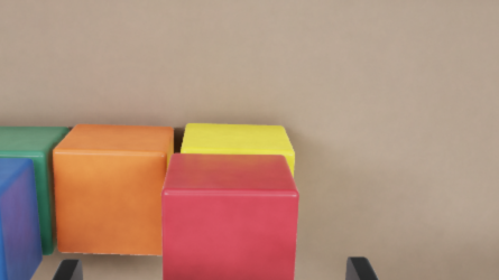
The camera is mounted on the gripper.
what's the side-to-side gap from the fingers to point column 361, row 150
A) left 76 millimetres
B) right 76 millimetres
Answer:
B
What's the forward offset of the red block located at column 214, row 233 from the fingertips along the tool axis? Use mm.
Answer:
14 millimetres.
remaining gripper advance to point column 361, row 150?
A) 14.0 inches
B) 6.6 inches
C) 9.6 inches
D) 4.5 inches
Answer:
D
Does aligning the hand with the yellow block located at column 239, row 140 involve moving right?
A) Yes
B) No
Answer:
A
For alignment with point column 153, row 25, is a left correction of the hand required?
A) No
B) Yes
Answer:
B
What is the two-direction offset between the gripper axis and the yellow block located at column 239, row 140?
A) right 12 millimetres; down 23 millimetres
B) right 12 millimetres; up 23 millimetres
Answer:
B
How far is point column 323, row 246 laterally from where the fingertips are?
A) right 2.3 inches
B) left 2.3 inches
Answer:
A
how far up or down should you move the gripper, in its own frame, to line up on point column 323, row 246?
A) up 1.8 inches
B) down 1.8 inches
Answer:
B
